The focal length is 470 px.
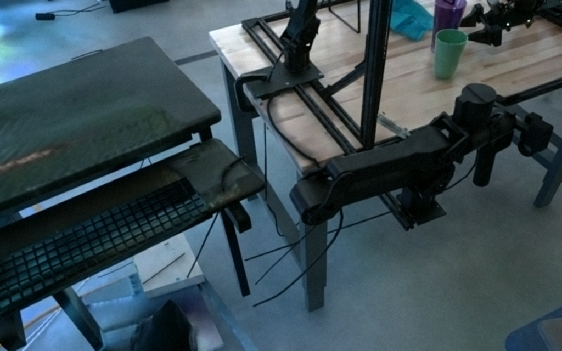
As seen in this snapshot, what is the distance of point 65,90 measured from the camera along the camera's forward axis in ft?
3.882

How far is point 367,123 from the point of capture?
3.628ft

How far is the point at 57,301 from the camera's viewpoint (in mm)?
1316

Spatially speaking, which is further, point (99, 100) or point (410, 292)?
point (410, 292)

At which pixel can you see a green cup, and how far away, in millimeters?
[444, 51], 1277 millimeters

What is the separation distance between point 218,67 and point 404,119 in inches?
77.08

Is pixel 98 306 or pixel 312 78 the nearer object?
pixel 312 78

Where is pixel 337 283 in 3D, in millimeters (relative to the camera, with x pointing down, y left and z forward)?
(422, -221, 1819)

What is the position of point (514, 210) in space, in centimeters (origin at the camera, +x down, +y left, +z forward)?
(15.3, -100.9, 201.9)

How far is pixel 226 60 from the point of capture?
1509 millimetres

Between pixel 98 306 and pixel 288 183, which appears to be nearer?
pixel 98 306

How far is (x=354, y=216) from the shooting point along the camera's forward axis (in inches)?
80.64

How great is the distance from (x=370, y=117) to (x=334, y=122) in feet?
0.604

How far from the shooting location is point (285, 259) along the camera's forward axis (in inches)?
75.35

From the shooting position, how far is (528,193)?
2084 mm

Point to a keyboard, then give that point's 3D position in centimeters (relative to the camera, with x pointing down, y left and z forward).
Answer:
(39, 275), at (18.5, 44.9, 87.0)

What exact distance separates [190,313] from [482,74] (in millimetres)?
1217

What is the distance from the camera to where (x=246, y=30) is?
5.273ft

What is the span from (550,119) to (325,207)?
210.8 cm
